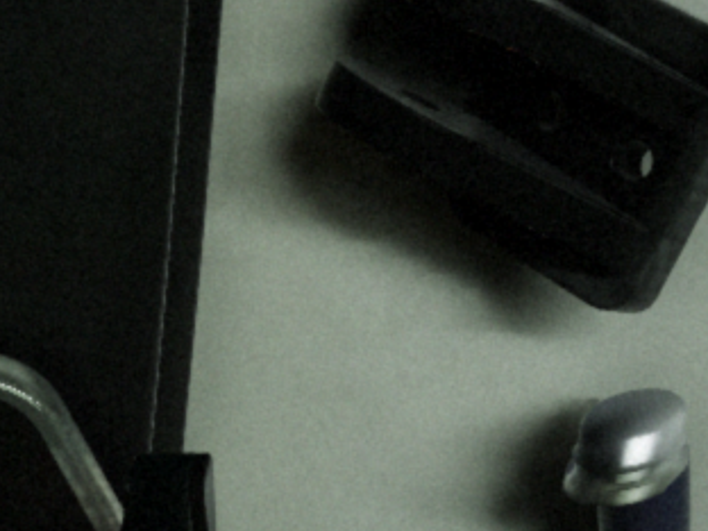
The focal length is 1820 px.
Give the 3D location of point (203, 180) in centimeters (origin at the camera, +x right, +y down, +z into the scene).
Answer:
(-2.0, -1.1, 23.8)

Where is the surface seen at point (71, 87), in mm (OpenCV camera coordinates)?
(-35, -22, 223)

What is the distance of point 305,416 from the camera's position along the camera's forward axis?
0.28m

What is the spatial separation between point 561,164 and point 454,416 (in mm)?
46

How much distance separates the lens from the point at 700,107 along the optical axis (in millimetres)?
240

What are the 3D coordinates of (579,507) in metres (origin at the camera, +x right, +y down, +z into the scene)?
(0.034, 0.037, 0.283)

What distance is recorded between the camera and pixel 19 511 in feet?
0.77

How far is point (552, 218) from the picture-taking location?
24.3 centimetres

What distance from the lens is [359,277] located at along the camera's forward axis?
10.64 inches

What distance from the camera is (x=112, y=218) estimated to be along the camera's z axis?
22.8 cm

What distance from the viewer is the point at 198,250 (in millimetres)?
241

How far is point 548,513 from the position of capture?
28.3 cm

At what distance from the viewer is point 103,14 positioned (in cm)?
22.1

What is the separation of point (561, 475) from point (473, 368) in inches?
0.87
